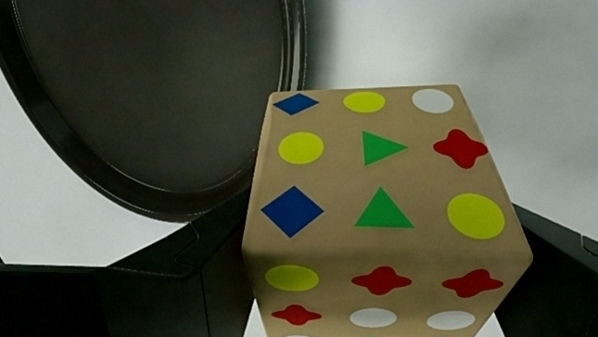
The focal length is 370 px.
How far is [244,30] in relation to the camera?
200mm

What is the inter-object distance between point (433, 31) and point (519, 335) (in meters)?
0.127

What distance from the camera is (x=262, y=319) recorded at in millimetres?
94

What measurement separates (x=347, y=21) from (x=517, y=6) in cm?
7.4

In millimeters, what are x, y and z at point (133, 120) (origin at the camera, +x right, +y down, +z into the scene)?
(-120, -36, 274)

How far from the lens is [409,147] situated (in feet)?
0.281

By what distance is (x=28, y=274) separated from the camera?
0.038m

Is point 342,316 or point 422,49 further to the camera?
point 422,49

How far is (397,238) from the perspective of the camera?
0.230 ft

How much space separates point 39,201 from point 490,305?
1.461 feet

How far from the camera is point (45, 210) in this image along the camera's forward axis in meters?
0.400

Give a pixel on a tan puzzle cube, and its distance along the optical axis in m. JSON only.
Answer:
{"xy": [398, 185], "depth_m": 0.078}

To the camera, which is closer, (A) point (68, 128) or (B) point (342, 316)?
(B) point (342, 316)

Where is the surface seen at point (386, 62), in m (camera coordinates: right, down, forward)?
(0.043, -0.052, 0.174)

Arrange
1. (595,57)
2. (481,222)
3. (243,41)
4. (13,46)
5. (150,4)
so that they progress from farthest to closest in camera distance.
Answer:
(13,46) > (150,4) > (243,41) > (595,57) > (481,222)

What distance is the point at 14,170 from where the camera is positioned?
398mm

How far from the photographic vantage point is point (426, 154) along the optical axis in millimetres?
84

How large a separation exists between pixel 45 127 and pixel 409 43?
29.2cm
